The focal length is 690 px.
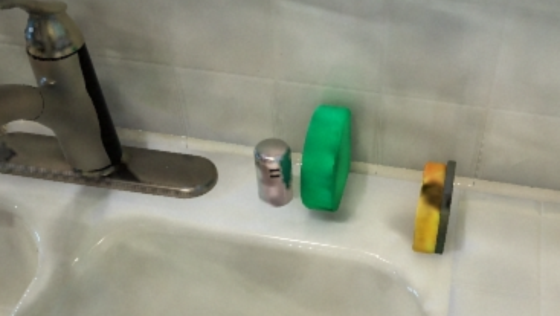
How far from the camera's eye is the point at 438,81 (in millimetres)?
687

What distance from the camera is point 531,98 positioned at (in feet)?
2.193

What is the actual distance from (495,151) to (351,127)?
0.158 m

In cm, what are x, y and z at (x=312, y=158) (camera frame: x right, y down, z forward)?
(3.3, 0.0, 68.9)

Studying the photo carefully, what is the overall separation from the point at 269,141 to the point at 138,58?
0.166 m

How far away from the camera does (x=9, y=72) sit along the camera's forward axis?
83.9 centimetres

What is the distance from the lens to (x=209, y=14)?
2.338ft

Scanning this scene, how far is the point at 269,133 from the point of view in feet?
2.606

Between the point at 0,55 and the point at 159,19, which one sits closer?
the point at 159,19

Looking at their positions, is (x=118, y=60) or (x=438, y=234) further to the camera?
(x=118, y=60)

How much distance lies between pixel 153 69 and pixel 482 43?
349 mm

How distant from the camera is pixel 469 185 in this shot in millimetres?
760

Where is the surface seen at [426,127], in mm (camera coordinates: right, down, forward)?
(156, -33, 728)

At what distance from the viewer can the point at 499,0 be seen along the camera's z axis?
0.614 metres

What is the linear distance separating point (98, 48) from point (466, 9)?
15.22 inches

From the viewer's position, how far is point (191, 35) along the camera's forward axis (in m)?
0.736

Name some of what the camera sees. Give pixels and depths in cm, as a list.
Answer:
- green sponge (331,139): 69.0 cm
- faucet handle (41,25): 68.0 cm
- yellow sponge (438,197): 66.6 cm
